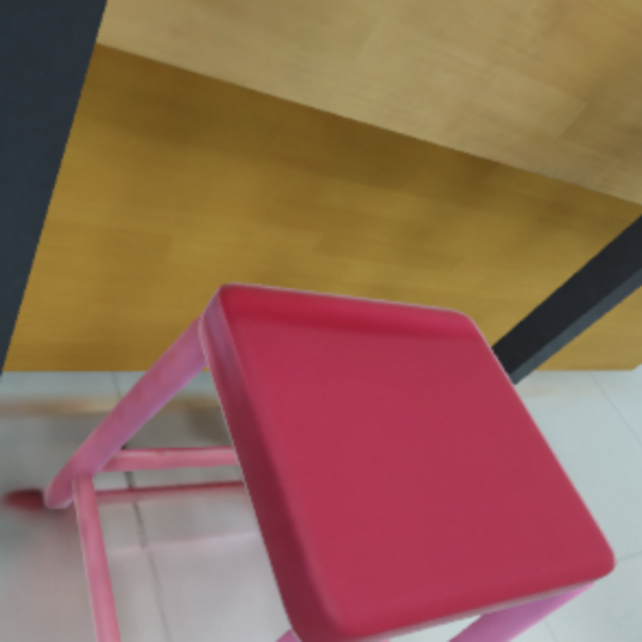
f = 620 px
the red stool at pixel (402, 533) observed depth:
36.4 cm
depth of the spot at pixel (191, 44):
42.2 cm
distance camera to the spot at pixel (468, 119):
58.6 cm
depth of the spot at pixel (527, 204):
90.0 cm
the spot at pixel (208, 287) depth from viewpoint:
76.5 cm
